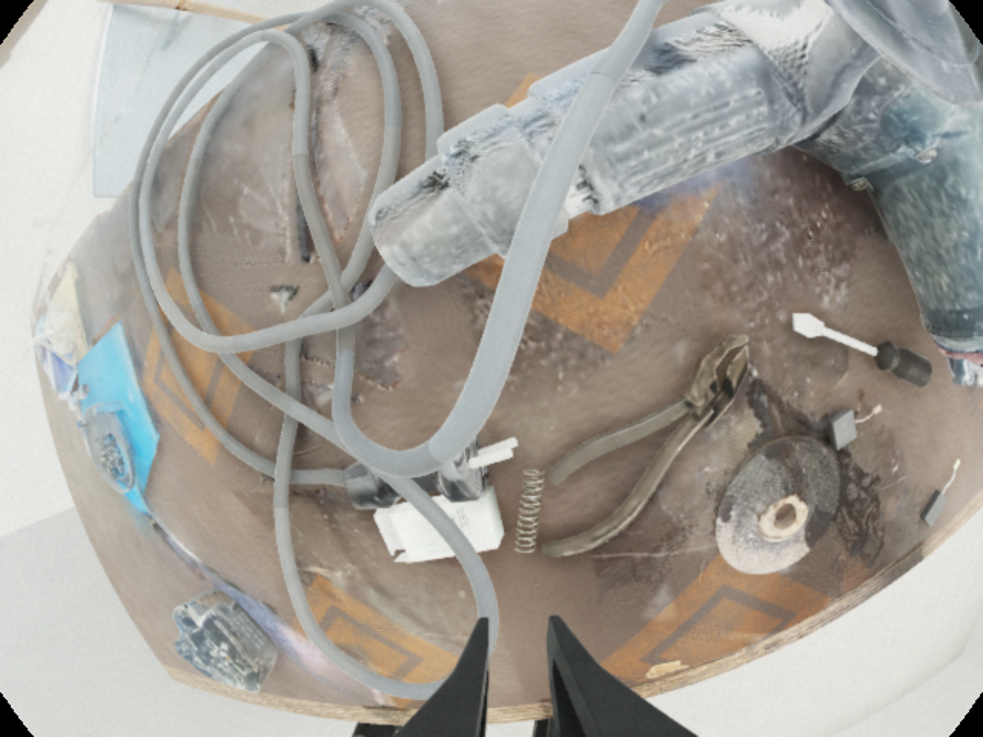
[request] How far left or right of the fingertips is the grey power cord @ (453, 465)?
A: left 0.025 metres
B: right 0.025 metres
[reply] A
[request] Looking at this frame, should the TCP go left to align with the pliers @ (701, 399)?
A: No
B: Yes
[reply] A
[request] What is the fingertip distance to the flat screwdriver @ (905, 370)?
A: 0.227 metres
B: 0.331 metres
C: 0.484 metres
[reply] A
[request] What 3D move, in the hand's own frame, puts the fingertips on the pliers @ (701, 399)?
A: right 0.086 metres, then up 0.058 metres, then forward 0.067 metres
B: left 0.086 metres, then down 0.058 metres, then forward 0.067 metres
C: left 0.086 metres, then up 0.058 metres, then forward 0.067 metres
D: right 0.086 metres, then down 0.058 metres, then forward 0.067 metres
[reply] A
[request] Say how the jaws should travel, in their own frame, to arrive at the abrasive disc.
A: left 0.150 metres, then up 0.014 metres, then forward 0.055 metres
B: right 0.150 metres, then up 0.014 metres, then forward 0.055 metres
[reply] B
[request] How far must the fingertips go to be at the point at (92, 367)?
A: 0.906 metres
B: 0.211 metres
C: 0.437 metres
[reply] C
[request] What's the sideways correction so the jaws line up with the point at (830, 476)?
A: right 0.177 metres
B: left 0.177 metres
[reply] A
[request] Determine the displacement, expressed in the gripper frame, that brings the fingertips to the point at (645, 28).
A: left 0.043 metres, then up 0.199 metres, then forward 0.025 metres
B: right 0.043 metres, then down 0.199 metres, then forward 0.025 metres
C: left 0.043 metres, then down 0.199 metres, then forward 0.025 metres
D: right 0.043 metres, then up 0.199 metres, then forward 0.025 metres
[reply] D
